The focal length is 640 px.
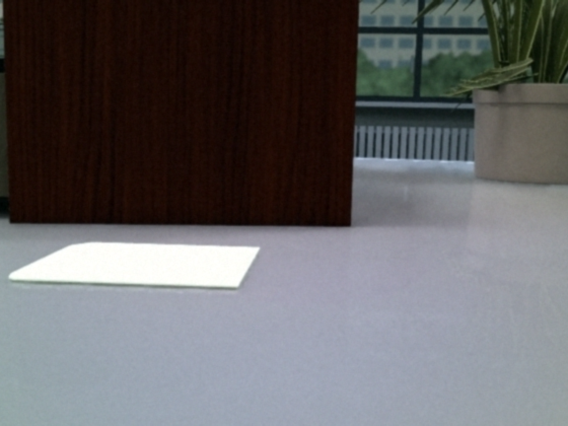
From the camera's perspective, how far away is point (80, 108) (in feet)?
1.491

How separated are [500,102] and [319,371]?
0.732m

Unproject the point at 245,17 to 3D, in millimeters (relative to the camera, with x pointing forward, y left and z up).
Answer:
(454, 28, 139)

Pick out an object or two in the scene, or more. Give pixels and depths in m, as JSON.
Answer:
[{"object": "green plant", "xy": [526, 131], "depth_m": 0.841}, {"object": "white card", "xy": [138, 267], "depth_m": 0.332}]

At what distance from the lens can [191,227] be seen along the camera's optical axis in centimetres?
46.8

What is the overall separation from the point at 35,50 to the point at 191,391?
1.113 ft

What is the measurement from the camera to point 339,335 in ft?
0.797

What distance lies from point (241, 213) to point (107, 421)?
30.9 centimetres

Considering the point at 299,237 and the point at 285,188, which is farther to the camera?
the point at 285,188

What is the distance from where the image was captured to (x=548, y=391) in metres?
0.197

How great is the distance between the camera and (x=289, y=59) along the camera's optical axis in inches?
18.15

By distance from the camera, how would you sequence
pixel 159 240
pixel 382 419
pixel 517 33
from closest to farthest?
pixel 382 419, pixel 159 240, pixel 517 33

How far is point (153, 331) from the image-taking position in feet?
0.794

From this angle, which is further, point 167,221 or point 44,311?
point 167,221

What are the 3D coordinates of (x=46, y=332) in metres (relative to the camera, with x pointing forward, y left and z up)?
(0.238, 0.089, -0.045)

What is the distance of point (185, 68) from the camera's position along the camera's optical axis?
0.456 m

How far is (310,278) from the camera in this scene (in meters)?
0.328

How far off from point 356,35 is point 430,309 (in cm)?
25.0
